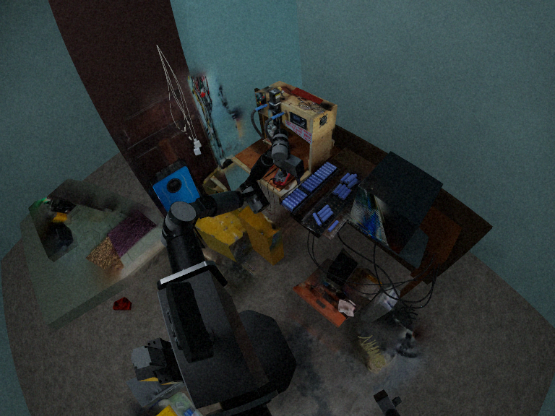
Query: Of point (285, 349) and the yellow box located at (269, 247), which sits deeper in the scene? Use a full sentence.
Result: Given point (285, 349) and the yellow box located at (269, 247), the farther one from the lens is the yellow box located at (269, 247).
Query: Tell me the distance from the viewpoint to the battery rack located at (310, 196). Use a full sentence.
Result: In camera coordinates, the battery rack located at (310, 196) has a depth of 1252 mm.
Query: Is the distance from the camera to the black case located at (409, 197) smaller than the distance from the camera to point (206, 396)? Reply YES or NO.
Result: NO
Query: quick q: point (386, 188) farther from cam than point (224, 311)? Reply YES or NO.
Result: YES
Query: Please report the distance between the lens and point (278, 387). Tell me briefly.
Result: The camera sees point (278, 387) at a depth of 1107 mm.
